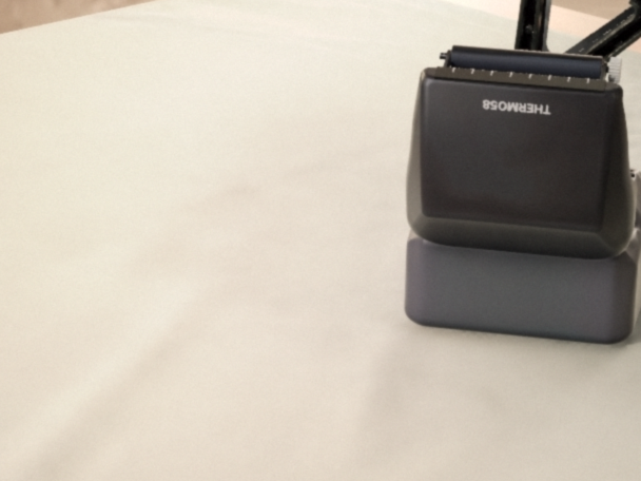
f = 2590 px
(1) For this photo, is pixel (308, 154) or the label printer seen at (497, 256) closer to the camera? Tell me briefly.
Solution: The label printer seen at (497, 256) is nearer.
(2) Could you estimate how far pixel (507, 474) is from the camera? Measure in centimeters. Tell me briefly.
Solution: Roughly 86.9 cm.
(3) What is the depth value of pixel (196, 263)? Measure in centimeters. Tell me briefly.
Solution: About 105.0 cm.
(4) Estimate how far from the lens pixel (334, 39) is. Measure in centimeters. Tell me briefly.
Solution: Roughly 136.6 cm.
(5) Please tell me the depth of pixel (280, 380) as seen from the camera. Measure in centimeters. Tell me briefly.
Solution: Close to 93.9 cm.
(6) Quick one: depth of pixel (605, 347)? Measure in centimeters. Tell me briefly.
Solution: 97.6 cm, roughly.
